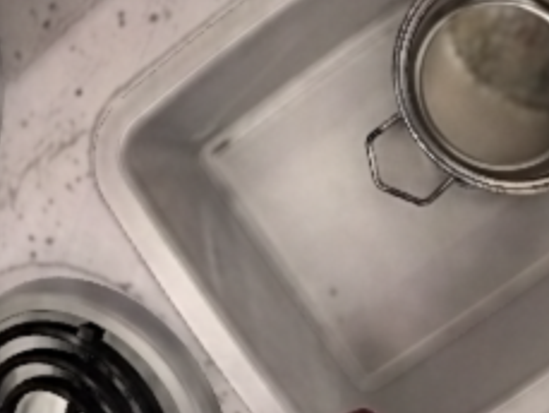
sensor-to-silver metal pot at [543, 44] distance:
24.8 centimetres
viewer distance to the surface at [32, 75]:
22.8 centimetres
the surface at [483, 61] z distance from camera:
25.4 centimetres
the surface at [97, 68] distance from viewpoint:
22.2 centimetres
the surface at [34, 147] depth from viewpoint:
22.9 centimetres
